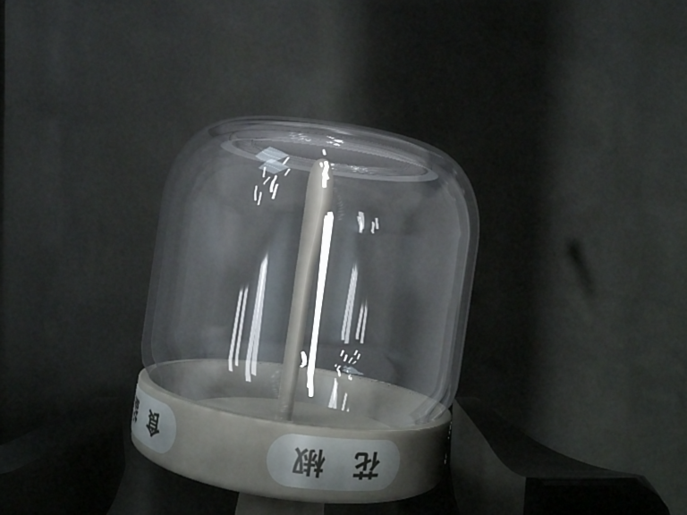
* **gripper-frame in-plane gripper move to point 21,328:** 3in to the left, then 1in up
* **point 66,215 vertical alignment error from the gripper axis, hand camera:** 2in up
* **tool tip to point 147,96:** 4in
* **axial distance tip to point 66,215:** 1in
